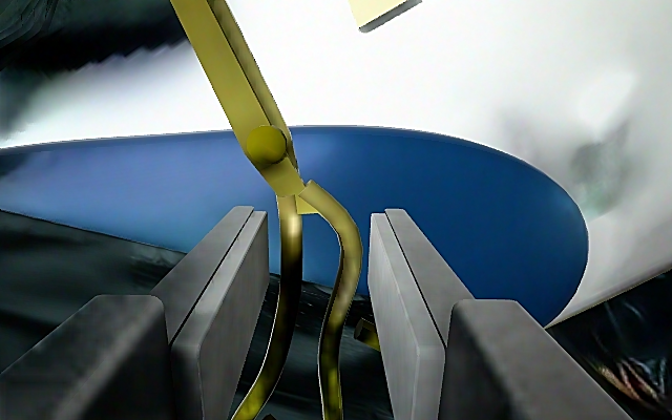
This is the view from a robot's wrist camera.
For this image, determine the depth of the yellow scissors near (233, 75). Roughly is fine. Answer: About 8 cm.
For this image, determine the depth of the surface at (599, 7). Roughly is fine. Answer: About 29 cm.
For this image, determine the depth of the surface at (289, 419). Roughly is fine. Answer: About 24 cm.
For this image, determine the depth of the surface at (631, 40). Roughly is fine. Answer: About 30 cm.
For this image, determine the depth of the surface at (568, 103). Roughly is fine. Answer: About 31 cm.
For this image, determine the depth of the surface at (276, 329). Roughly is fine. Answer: About 10 cm.
